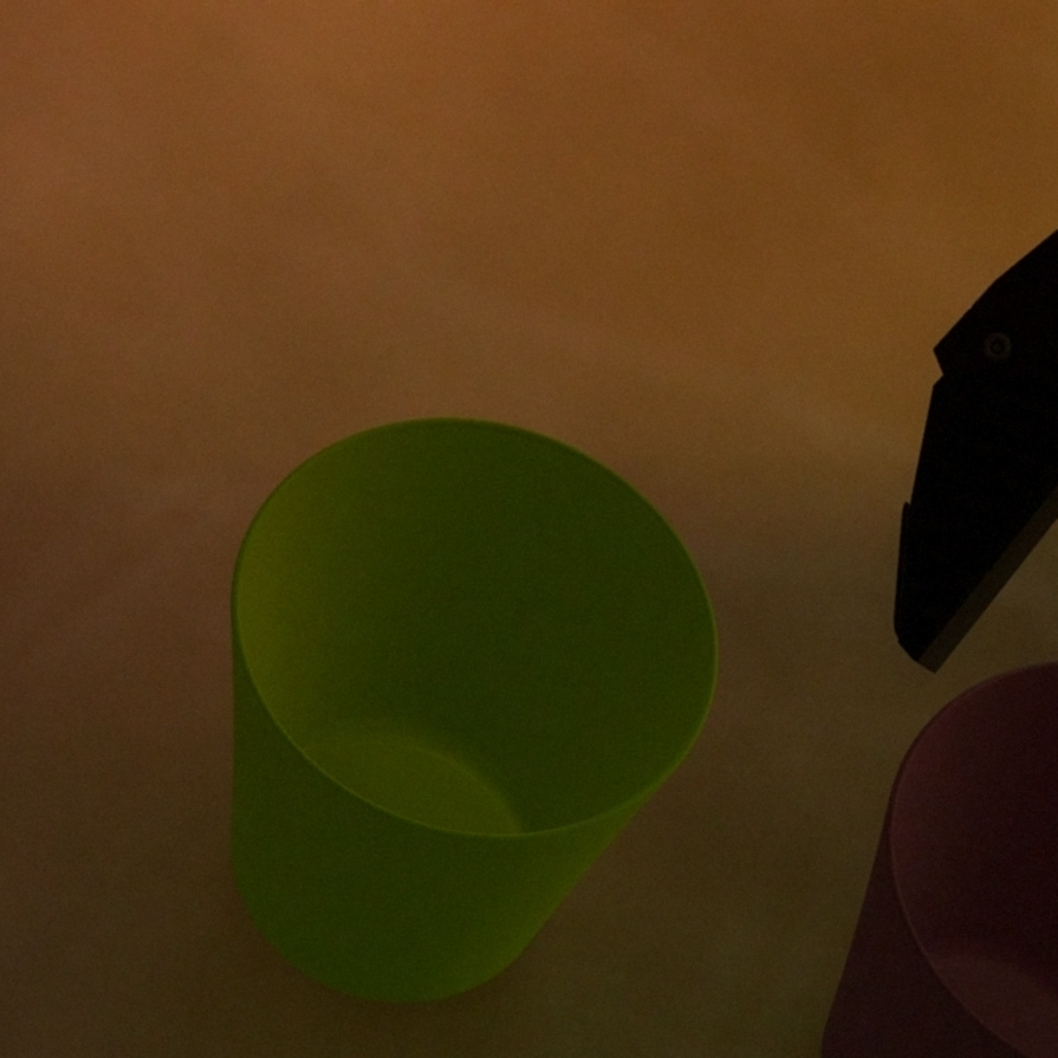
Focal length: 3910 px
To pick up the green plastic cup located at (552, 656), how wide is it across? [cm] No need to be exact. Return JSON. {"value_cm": 8}
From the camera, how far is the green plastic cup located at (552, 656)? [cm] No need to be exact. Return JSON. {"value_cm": 68}
